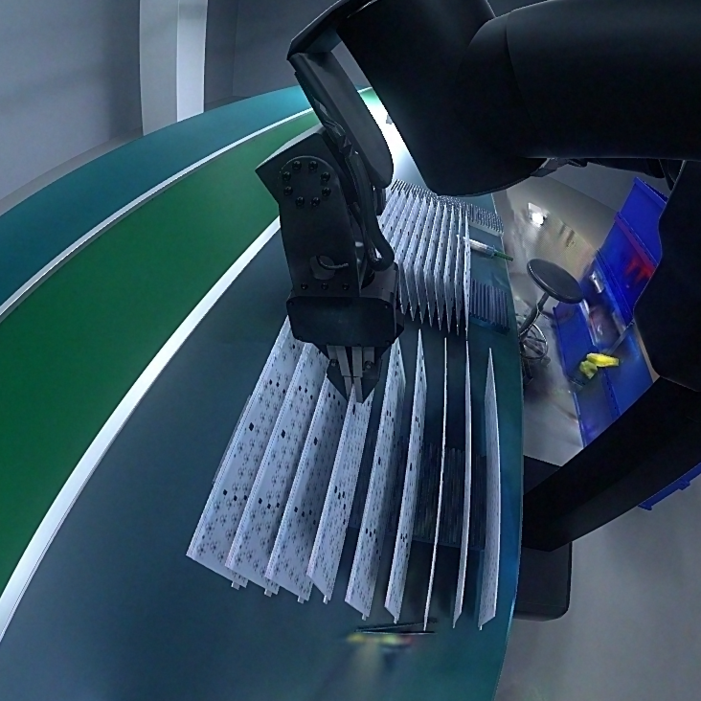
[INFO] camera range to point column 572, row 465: 84.4 centimetres
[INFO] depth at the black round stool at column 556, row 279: 157.2 centimetres
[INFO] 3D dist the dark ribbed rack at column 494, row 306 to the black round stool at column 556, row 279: 101.8 centimetres
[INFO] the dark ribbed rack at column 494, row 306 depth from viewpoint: 81.8 centimetres
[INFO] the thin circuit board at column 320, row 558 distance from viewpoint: 25.6 centimetres
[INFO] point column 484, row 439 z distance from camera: 59.3 centimetres
